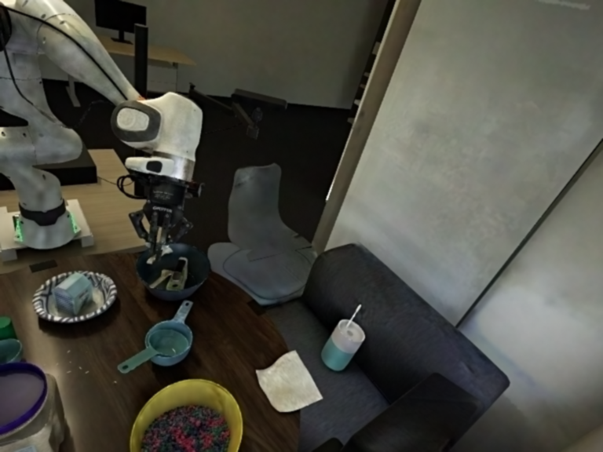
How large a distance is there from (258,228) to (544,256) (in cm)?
154.1

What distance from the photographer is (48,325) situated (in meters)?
0.690

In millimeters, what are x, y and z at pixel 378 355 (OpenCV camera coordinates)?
(352, 592, 1509)

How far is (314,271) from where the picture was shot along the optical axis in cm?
178.7

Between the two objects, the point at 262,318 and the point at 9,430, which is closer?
the point at 9,430

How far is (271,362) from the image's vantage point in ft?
2.493

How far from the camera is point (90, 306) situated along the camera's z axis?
75.0cm

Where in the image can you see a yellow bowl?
(155,408)

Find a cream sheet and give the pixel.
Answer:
[283,383]

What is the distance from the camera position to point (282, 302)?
1842mm

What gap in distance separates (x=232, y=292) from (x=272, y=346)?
19.2cm

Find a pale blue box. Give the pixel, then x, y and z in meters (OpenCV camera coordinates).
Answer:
(75,289), at (-0.477, 0.134, 0.701)

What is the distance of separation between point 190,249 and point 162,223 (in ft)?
0.649

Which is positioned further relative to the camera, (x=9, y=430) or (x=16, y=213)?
(x=16, y=213)

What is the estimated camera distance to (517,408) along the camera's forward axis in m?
1.509

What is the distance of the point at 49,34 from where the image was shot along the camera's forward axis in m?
0.678

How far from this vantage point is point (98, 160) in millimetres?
1714

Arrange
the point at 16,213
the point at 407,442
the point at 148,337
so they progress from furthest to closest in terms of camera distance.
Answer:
the point at 16,213, the point at 407,442, the point at 148,337

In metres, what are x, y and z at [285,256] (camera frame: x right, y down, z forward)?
(-0.102, 0.196, 2.099)

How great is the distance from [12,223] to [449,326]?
69.21 inches
